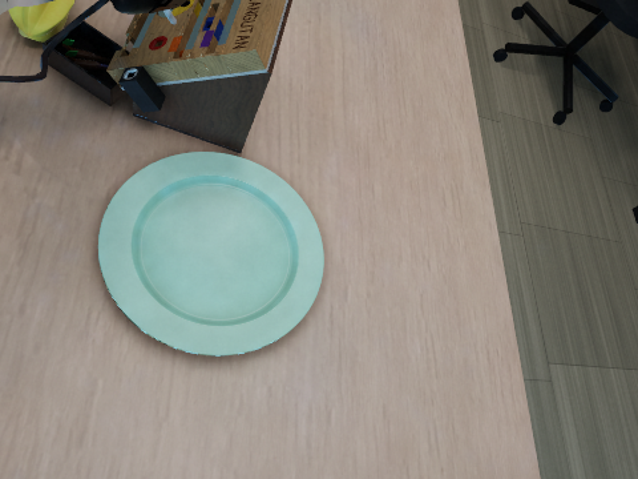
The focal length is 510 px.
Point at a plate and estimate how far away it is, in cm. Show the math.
Pixel: (161, 232)
Edges: (132, 175), (288, 331)
Size in pixels = sqrt((288 - 132)**2 + (331 - 175)**2) = 221 px
True size ~ 24.5 cm
Distance from the camera = focal length * true size / size in pixels = 510 * 24.5 / 221 = 56.5 cm
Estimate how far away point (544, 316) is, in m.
1.667
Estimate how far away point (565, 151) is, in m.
2.095
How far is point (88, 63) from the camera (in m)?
0.601
